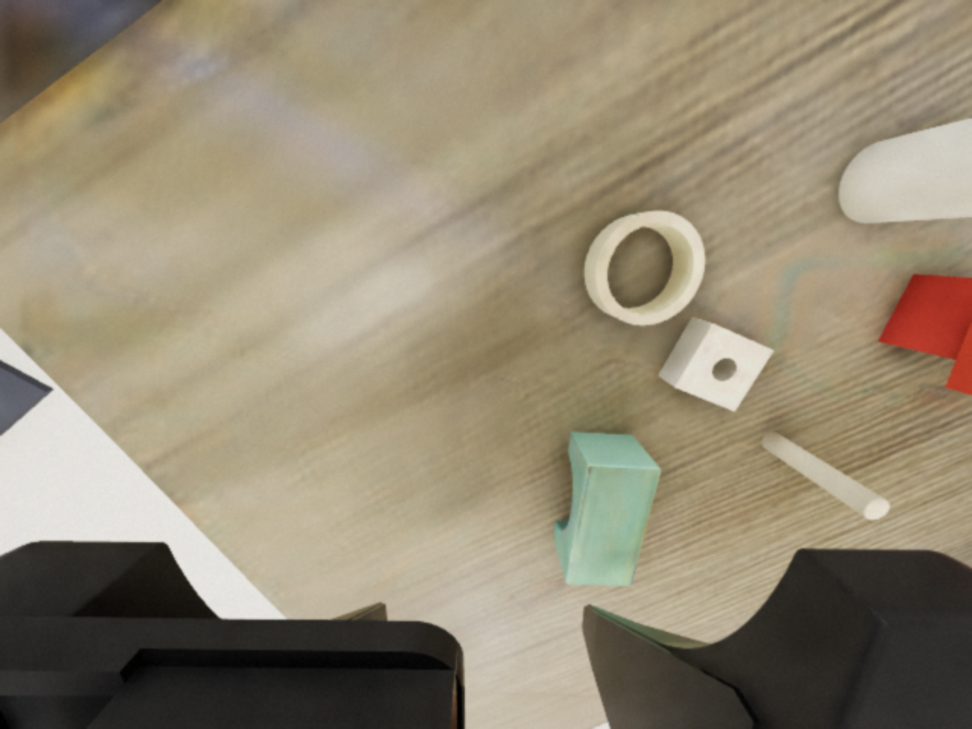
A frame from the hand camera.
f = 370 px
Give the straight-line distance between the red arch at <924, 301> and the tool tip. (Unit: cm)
Around 21.3 cm, I'd say.
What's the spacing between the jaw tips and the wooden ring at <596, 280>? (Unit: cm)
I estimate 13.1 cm.
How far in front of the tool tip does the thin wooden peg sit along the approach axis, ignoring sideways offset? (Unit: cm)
The thin wooden peg is 1.6 cm ahead.
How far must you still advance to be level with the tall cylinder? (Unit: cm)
That'd be 1.9 cm.
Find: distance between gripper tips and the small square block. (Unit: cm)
12.5 cm in a straight line.
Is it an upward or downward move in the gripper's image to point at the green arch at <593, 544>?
It has to go up to point at the green arch at <593, 544>.
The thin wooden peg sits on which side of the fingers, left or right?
From what I can see, right.
